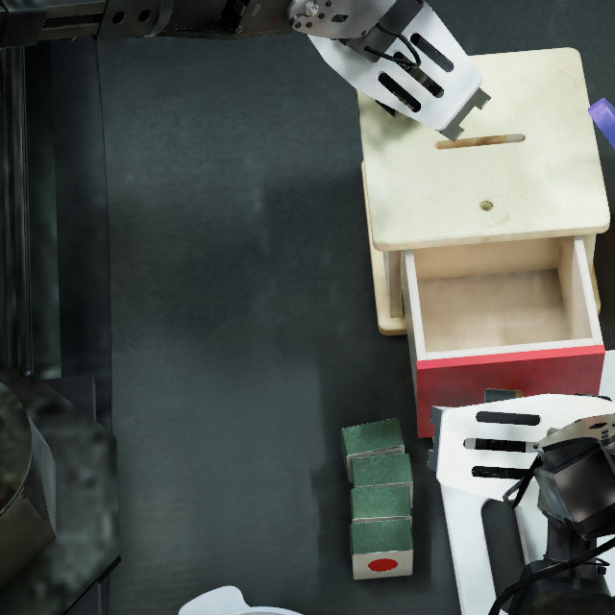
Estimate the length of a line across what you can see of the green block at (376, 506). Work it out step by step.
Actual size ~ 3.7 cm
Opposite edges: (350, 506), (411, 506)
Apparent size = 411 - 350 = 61 px
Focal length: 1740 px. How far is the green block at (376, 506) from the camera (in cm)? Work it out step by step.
Distance from the camera = focal length * actual size / apparent size = 1740 * 3.7 / 61 = 105.5 cm
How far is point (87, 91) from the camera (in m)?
1.321
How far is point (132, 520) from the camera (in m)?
1.115
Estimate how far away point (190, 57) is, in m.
1.334
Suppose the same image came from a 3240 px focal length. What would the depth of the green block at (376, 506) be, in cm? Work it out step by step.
Distance from the camera = focal length * actual size / apparent size = 3240 * 3.7 / 61 = 196.5 cm
